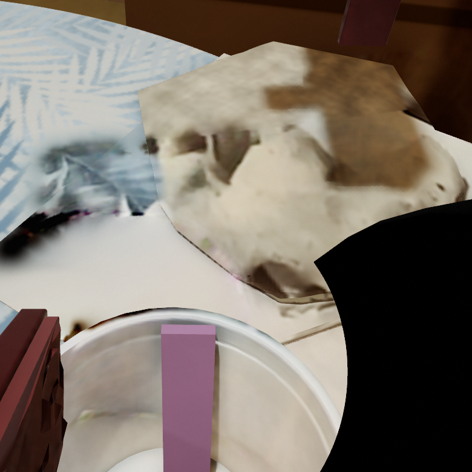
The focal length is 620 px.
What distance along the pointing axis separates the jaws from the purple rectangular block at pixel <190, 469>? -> 149 mm
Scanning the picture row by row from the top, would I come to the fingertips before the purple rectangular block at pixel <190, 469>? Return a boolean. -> true
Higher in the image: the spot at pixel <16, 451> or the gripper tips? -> the gripper tips
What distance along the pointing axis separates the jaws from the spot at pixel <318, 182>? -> 315 mm
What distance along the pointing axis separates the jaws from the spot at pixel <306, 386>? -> 112 mm
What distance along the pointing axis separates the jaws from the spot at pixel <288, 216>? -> 293 mm
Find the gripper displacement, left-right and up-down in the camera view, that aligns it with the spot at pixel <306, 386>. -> right 42 mm / down 57 mm
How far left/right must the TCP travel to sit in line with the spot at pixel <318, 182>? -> right 94 mm
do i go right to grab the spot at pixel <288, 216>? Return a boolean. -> true
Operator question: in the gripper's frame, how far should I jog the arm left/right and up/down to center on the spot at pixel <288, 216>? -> right 71 mm / down 33 mm
